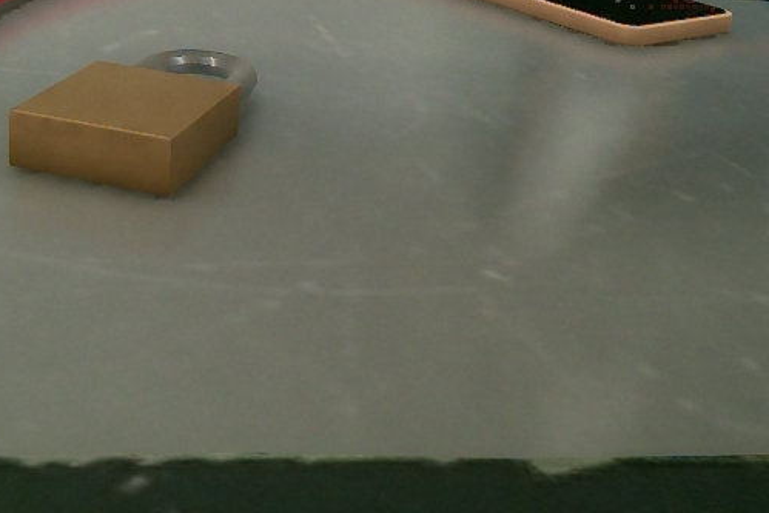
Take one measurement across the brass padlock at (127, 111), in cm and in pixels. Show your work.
True span ~ 5.7 cm
Opposite edges: (37, 93), (237, 133)
Span in pixels = sqrt((237 - 37)**2 + (133 - 93)**2) = 204 px
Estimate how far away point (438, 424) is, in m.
0.217
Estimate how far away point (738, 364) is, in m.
0.246
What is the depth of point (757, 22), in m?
0.536
